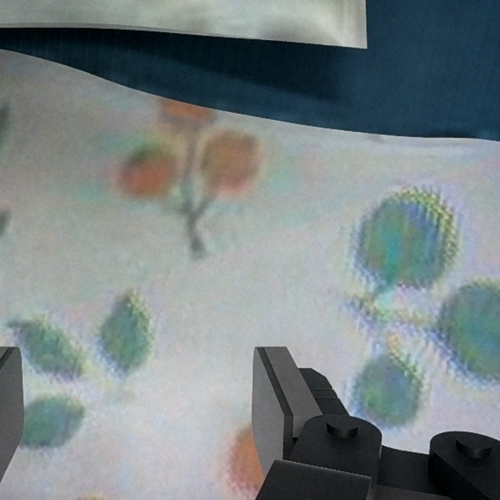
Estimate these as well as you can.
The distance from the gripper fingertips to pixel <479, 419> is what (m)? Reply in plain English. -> The straight-line distance between the gripper tips and pixel <479, 419> is 0.122 m.
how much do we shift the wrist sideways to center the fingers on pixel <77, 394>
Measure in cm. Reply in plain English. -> Relative to the jaws, the side-to-side position of pixel <77, 394> is 2.2 cm left.
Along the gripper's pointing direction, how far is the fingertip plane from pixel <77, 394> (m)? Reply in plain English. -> Depth-wise, along the approach, pixel <77, 394> lies in front of the fingers by 0.063 m.
